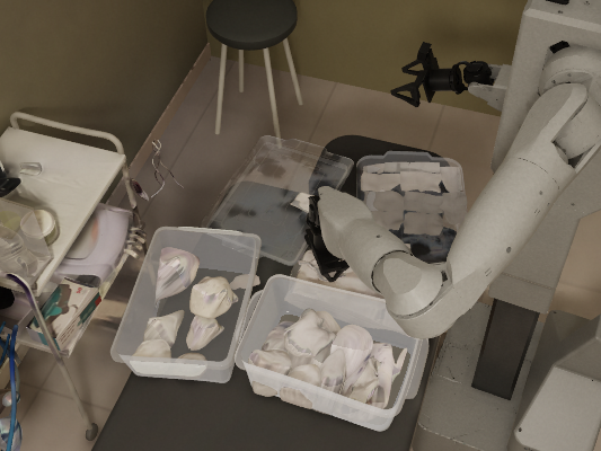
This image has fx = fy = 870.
[INFO] depth of the cart seen at (63, 178): 2.5 meters
[INFO] the spot at pixel (98, 121) z distance from camera: 3.2 meters
[INFO] depth reading for the spot at pixel (19, 3): 2.5 meters
